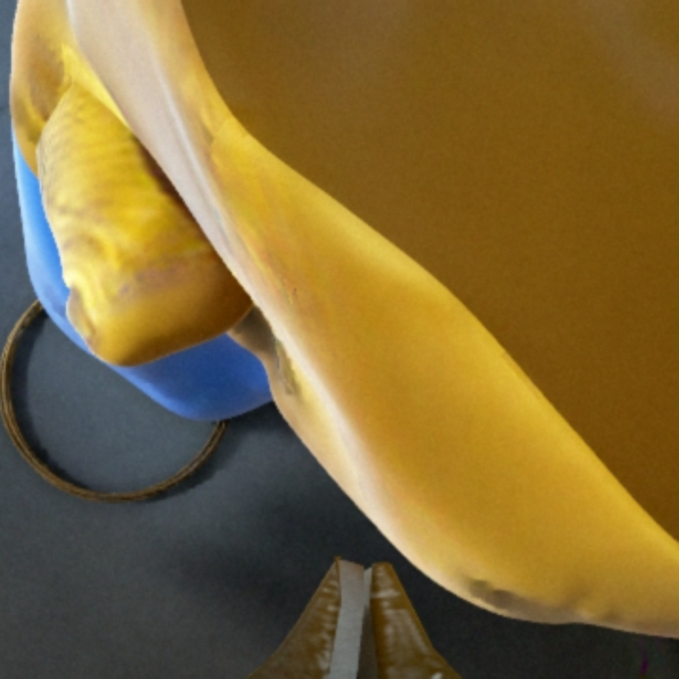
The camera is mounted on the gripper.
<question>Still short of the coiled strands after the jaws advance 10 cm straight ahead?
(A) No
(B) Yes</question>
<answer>(B)</answer>
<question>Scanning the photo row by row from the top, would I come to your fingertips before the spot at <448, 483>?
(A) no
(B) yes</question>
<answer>(A)</answer>
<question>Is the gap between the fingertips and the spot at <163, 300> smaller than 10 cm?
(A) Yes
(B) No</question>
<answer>(A)</answer>
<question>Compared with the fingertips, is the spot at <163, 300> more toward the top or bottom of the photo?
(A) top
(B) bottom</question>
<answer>(A)</answer>
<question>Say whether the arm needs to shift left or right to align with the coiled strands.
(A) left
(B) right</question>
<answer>(A)</answer>
